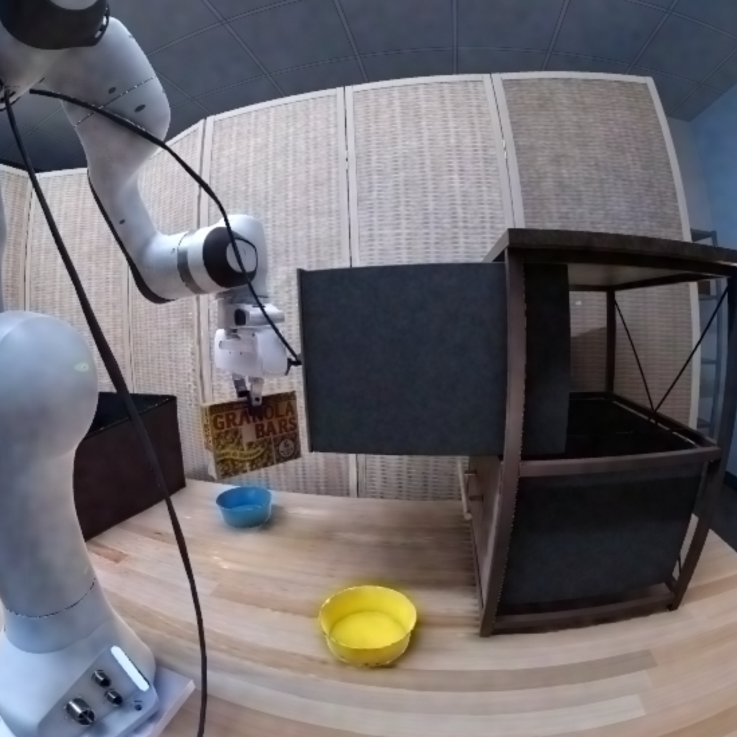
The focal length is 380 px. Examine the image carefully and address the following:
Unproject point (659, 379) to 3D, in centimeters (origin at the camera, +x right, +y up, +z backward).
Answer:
(66.2, -2.4, -68.0)

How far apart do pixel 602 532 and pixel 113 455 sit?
838 mm

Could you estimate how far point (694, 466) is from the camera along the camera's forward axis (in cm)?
32.8

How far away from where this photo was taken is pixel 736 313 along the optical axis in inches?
10.87

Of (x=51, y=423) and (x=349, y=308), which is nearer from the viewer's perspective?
(x=51, y=423)

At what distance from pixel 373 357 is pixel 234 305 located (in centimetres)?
26.0

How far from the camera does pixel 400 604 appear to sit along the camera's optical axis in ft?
1.375

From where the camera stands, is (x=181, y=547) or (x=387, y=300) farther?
(x=387, y=300)

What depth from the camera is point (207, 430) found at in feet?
1.771

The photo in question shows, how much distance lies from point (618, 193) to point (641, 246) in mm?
561

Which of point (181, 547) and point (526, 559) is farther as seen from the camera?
point (526, 559)

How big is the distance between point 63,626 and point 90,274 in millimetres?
1200

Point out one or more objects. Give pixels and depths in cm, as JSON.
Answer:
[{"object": "granola bar box", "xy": [239, 434], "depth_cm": 56.7}, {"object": "yellow bowl", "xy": [357, 634], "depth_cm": 39.5}, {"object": "blue bowl", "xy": [257, 512], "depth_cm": 67.2}]

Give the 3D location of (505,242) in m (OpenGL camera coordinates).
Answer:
(0.127, 0.116, -0.321)

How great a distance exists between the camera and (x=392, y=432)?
38.7 cm

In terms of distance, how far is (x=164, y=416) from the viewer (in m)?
0.781

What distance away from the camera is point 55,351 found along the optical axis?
0.566 ft

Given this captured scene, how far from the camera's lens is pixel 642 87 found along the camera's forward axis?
577 mm
